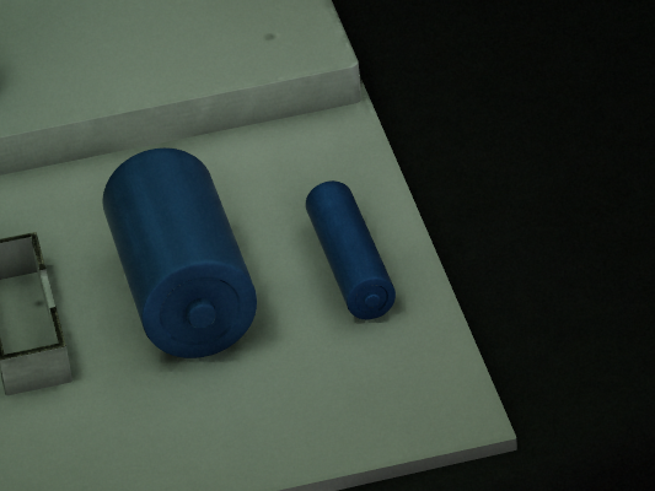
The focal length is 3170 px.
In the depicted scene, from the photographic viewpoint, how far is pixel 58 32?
3.253ft

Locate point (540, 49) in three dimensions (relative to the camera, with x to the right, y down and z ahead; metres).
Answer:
(0.067, -0.062, 0.997)

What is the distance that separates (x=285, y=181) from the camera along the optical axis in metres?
0.941

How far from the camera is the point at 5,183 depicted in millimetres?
953

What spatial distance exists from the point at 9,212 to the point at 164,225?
8.2 centimetres

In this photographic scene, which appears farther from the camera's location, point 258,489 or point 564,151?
point 564,151

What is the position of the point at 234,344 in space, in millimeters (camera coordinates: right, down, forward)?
(-26, 27, 882)

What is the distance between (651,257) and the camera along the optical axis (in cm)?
90.7

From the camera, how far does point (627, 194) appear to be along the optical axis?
0.932 metres

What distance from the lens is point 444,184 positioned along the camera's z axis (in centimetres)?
94.4

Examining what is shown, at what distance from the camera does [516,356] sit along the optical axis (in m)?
0.877

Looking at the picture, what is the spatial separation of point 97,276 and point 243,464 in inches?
3.82

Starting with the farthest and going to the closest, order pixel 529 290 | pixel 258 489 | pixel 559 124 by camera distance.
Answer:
1. pixel 559 124
2. pixel 529 290
3. pixel 258 489

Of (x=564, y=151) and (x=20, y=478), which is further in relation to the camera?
(x=564, y=151)

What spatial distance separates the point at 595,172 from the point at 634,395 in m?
0.107

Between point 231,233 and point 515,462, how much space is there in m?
0.108

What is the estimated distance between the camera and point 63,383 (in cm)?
87.4

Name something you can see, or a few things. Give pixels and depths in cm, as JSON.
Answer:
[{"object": "thin blue cylinder", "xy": [338, 230], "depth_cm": 89.6}, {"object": "large blue cylinder", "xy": [186, 212], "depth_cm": 87.8}]
